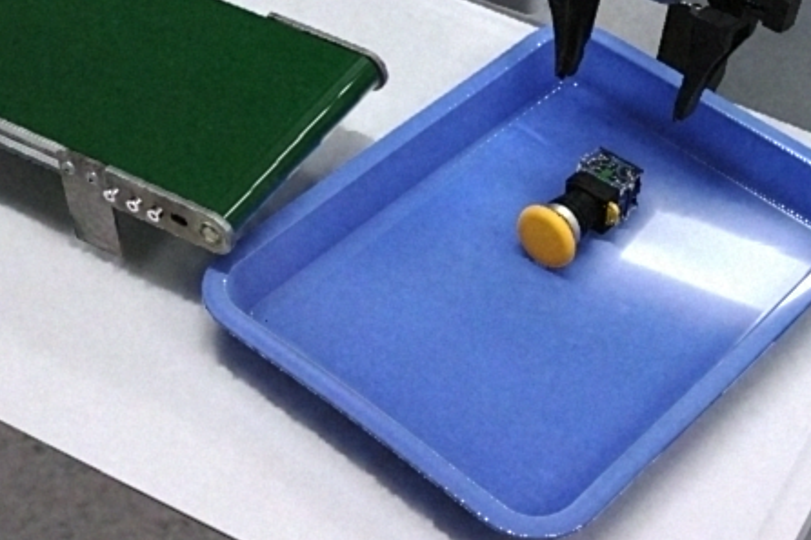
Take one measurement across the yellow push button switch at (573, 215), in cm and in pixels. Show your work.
Real size ~ 8.0 cm
Edge pixels: (531, 256), (630, 163)
Size in the image = sqrt((630 - 531)**2 + (256 - 163)**2) = 136 px
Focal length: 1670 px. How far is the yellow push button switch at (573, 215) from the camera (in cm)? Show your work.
Depth = focal length * real size / size in the image = 1670 * 8.0 / 136 = 98.2 cm
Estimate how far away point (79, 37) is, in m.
0.94
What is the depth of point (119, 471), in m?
0.83
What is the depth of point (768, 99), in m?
2.18
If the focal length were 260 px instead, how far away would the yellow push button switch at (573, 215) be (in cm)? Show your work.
Depth = focal length * real size / size in the image = 260 * 8.0 / 136 = 15.3 cm
